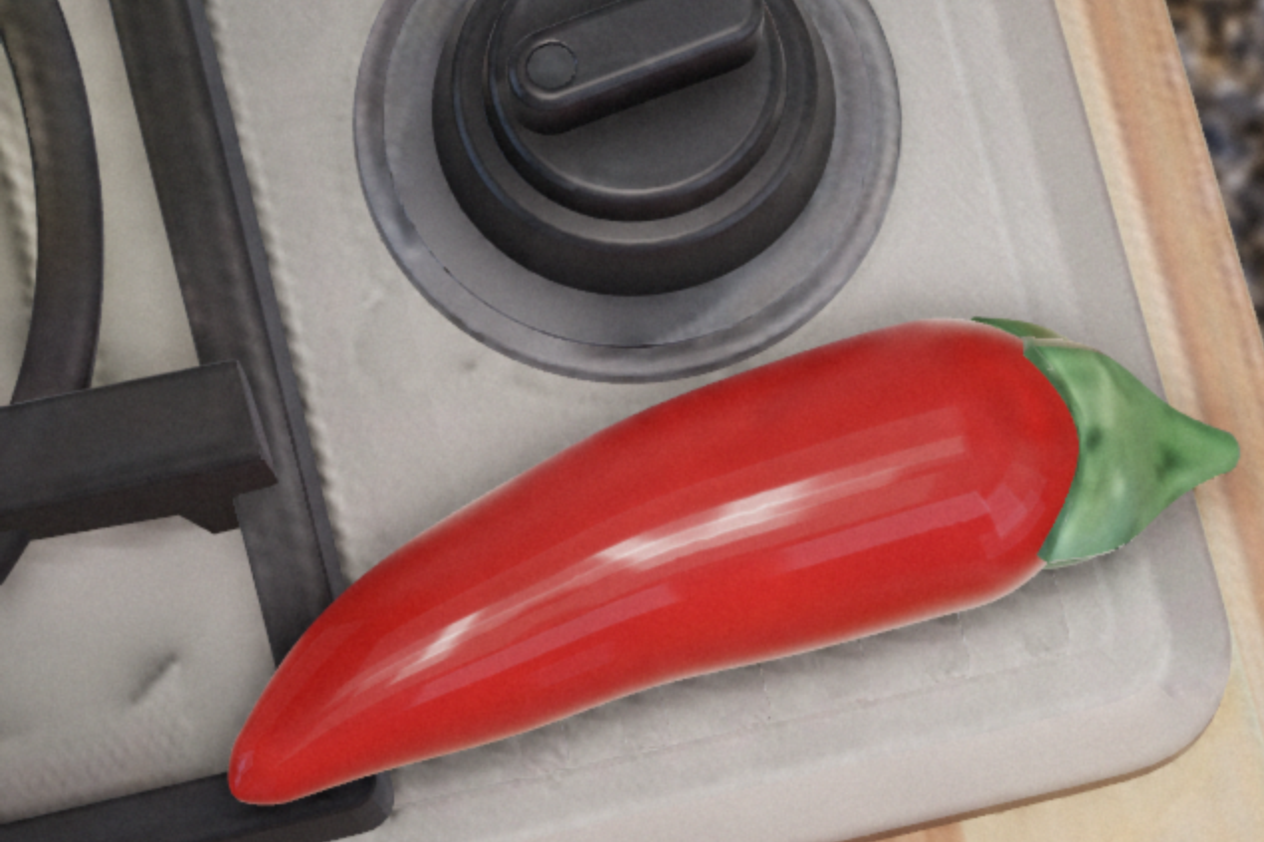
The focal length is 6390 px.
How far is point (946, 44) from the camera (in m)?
0.588
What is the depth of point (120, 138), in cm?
58.0
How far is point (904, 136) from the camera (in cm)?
58.5
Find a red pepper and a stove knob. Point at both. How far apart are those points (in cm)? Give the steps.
Red pepper: pixel (759, 460), depth ~ 54.9 cm
Stove knob: pixel (630, 174), depth ~ 56.7 cm
Offset across the image ~ 2.8 cm
Depth offset = 56.7 - 54.9 = 1.8 cm
Distance = sqrt(offset across the image**2 + depth offset**2) = sqrt(2.8**2 + 1.8**2) = 3.3 cm
